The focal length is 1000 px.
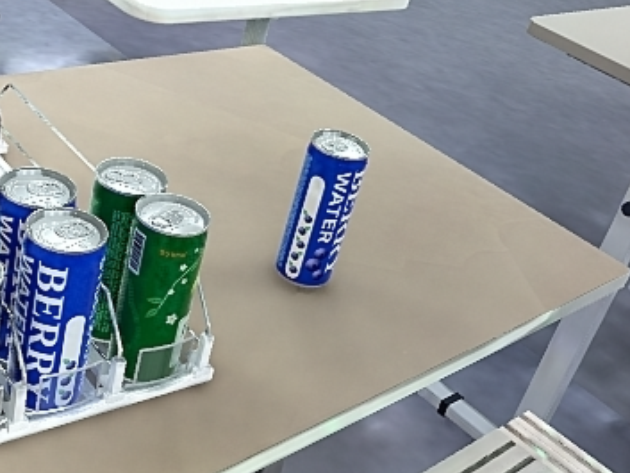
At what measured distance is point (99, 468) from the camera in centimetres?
64.1

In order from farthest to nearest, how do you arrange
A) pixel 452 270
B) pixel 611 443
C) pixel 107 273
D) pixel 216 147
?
pixel 611 443 > pixel 216 147 > pixel 452 270 > pixel 107 273

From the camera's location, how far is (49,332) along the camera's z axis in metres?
0.62

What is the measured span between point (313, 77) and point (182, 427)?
2.403 feet

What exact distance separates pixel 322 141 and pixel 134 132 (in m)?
0.30

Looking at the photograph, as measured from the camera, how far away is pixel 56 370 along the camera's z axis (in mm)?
634

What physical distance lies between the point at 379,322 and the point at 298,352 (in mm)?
99

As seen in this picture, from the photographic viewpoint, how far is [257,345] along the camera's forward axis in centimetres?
80.1

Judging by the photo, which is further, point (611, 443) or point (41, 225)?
point (611, 443)

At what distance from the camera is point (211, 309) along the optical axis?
0.83 meters

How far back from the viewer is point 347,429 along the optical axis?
2138 millimetres

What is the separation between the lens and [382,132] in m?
1.23

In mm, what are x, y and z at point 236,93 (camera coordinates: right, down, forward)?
(-97, -175, 1226)

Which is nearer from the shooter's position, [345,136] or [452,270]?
[345,136]

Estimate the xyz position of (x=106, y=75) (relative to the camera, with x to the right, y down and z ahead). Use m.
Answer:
(-0.249, -0.191, 1.175)

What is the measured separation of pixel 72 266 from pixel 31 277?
0.095 feet

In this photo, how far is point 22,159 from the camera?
95.7 centimetres
